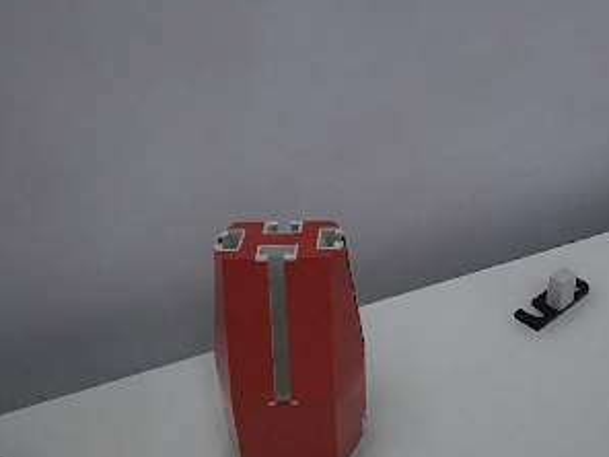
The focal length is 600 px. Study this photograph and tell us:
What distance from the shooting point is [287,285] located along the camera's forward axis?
214mm

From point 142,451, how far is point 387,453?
0.101m

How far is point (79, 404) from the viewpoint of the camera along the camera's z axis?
0.298 m

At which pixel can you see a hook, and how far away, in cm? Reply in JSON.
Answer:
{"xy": [552, 309], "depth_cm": 31.4}

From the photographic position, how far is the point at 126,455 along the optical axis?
0.270 m

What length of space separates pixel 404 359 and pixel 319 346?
0.313ft

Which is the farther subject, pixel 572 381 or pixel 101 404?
pixel 101 404

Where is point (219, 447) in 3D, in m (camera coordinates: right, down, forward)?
(-0.034, 0.091, 0.268)

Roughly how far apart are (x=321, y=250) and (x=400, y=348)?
0.116 m

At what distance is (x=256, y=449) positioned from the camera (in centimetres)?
24.1

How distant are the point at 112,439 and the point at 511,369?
18.1 centimetres

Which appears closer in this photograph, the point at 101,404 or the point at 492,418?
the point at 492,418

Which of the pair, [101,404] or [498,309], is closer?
[101,404]

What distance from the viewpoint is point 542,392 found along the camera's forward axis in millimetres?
273

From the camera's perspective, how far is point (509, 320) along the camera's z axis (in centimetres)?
31.7

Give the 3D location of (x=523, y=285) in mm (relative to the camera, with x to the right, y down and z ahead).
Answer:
(128, 34, 342)

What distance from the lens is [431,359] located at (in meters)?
0.299

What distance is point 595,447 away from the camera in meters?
0.245
